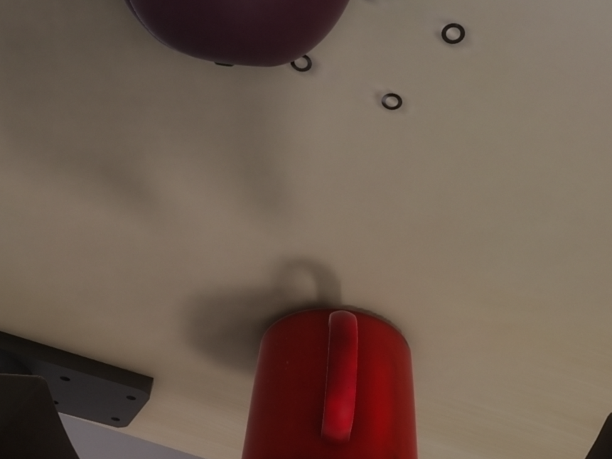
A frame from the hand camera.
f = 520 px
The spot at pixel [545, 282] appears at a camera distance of 224 mm.
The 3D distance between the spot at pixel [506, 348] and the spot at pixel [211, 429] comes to 219 mm.
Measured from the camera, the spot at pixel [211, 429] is 378 mm away.
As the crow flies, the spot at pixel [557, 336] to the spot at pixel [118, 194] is 212 mm.
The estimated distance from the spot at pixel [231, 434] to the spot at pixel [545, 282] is 254 mm.
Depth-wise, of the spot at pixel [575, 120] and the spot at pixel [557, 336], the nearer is the spot at pixel [575, 120].
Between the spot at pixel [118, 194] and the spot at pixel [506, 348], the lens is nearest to the spot at pixel [118, 194].
